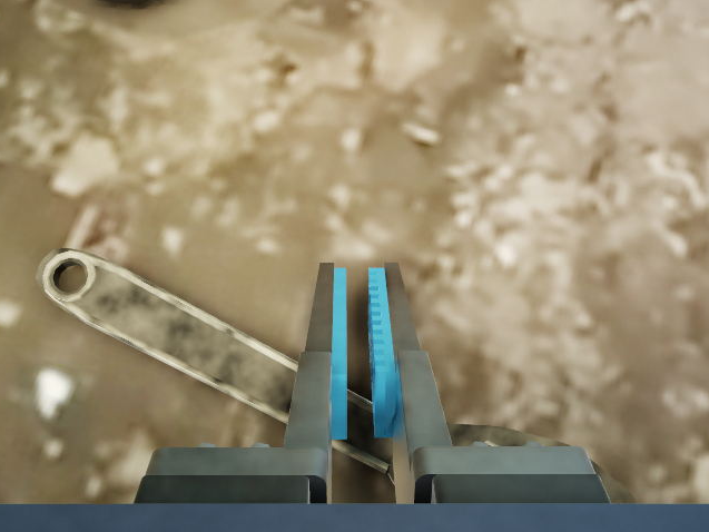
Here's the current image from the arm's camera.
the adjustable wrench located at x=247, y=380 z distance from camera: 7.8 inches.
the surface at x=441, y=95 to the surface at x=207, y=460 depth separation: 4.5 inches.
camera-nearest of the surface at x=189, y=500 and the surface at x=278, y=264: The surface at x=189, y=500.
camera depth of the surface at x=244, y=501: 4.1 inches.
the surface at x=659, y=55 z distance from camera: 9.0 inches.
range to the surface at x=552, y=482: 4.2 inches.
